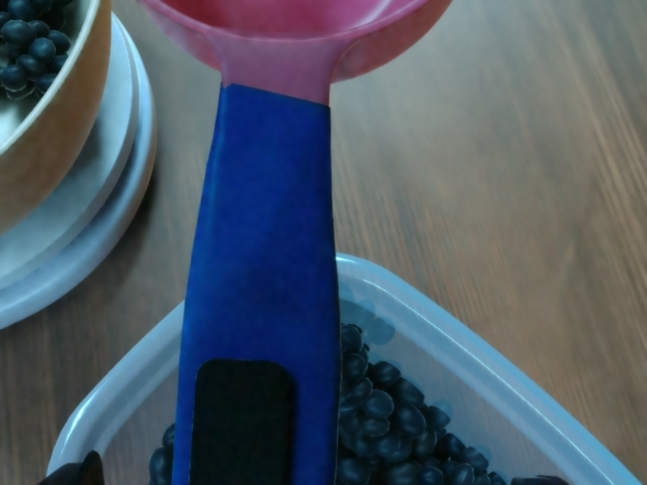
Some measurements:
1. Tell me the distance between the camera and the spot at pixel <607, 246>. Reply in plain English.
That's 11.2 in.
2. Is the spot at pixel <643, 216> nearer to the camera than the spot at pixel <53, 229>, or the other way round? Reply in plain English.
Pretty sure it's the spot at pixel <53, 229>.
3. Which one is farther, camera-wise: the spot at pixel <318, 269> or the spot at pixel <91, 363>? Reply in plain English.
Probably the spot at pixel <91, 363>.
